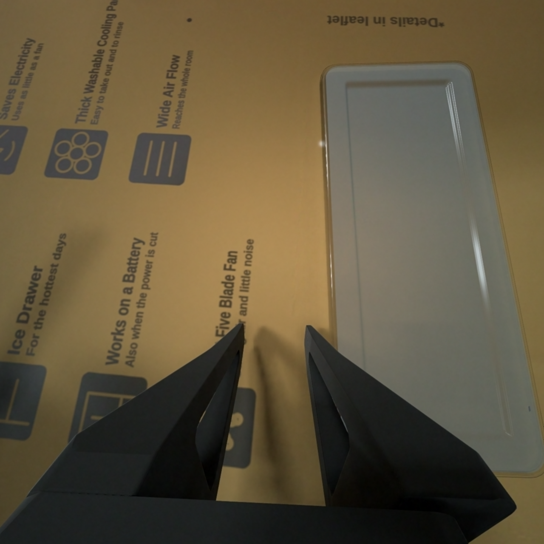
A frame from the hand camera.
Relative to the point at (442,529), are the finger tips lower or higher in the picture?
Higher.

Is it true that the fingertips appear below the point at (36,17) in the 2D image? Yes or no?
Yes.

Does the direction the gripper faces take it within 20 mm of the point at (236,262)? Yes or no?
No.

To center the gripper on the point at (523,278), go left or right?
Right.

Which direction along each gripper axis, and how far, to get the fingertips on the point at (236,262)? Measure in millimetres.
Left by 28 mm; up by 30 mm; forward by 37 mm.

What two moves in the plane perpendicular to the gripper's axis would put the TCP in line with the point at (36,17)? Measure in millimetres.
Left by 228 mm; up by 225 mm.

